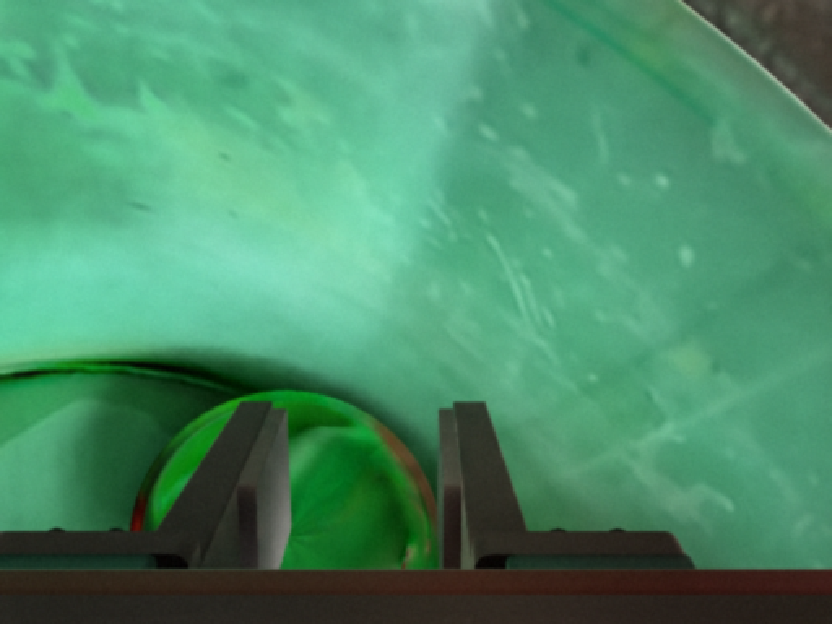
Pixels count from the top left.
| the spot at pixel (30, 251) side relative to gripper (left/right) | left |
| the spot at pixel (667, 309) horizontal side vs hand | right |
| finger-to-spot at pixel (238, 350) gap | 139 mm |
| tool-frame up/down offset to the spot at pixel (30, 251) | 29 mm up |
